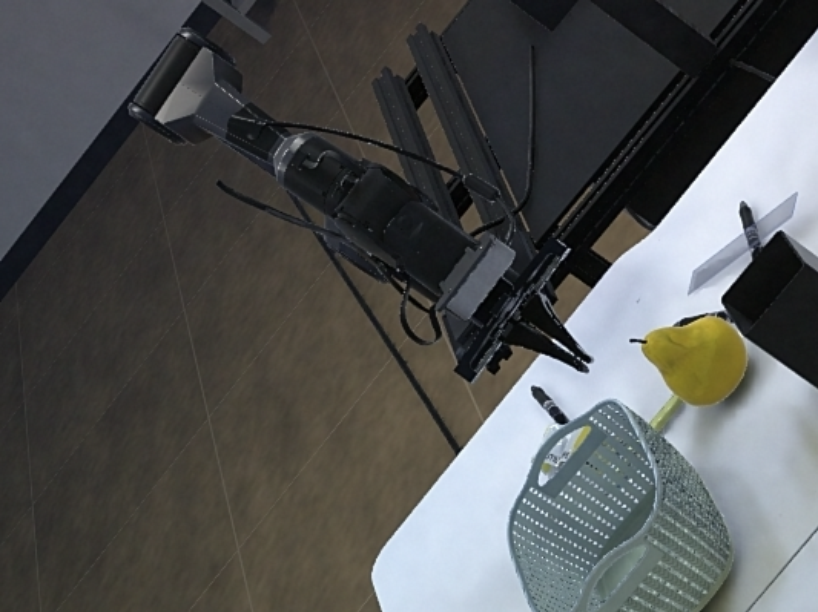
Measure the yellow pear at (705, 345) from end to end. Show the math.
Actual size ≈ 7.2 cm
Opposite edges: (664, 380), (730, 325)
Size in the image = √((730 − 664)² + (380 − 325)²) = 86 px
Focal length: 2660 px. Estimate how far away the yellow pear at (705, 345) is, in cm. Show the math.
Depth = focal length × actual size ÷ size in the image = 2660 × 7.2 ÷ 86 = 222.7 cm
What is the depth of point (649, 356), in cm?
220.0
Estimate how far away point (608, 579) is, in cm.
221.1
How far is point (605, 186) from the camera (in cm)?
269.8
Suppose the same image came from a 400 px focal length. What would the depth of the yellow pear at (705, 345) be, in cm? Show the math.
Depth = focal length × actual size ÷ size in the image = 400 × 7.2 ÷ 86 = 33.5 cm
